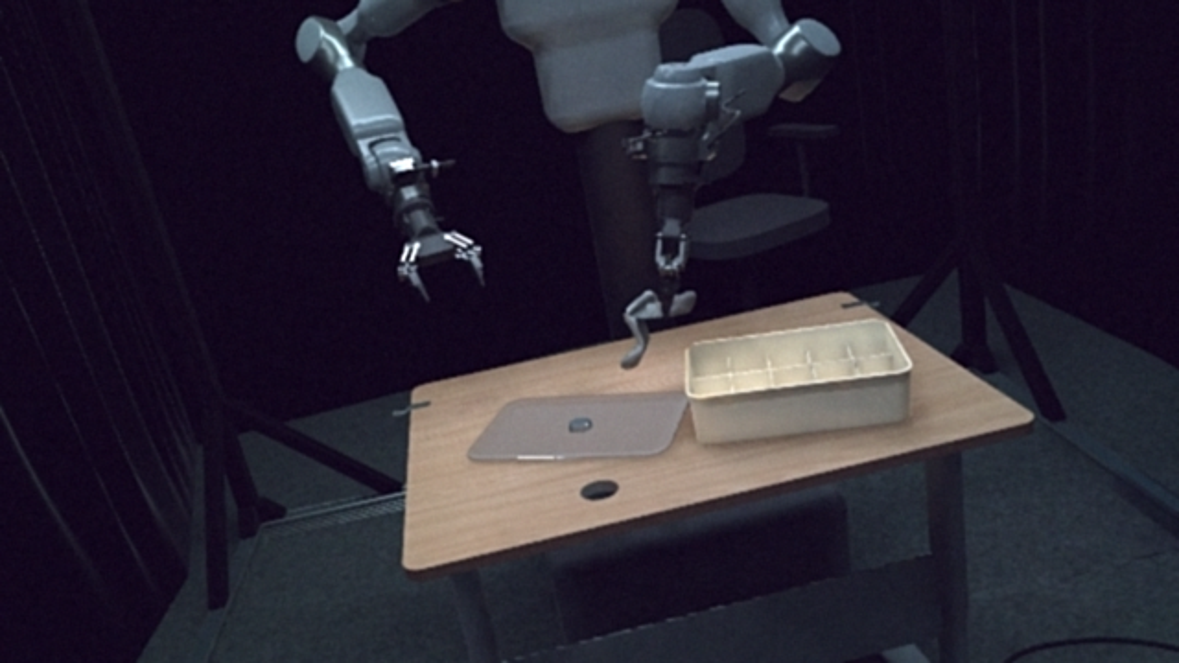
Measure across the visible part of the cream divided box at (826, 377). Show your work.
Real size: about 28.1 cm
Opposite edges: (687, 394), (911, 368)
Size in pixels = sqrt((911 - 687)^2 + (394 - 368)^2) = 226 px
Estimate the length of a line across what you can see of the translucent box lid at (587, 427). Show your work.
Real size: about 29.5 cm
Opposite edges: (483, 432), (679, 423)
Size in pixels = sqrt((679 - 483)^2 + (432 - 423)^2) = 196 px
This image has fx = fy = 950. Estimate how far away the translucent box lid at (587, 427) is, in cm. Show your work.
Depth = focal length * real size / size in pixels = 950 * 29.5 / 196 = 143.0 cm
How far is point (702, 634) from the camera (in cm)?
137.7
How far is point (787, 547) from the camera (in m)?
1.735
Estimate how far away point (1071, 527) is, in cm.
198.7
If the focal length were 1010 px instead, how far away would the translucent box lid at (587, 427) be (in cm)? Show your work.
Depth = focal length * real size / size in pixels = 1010 * 29.5 / 196 = 152.0 cm
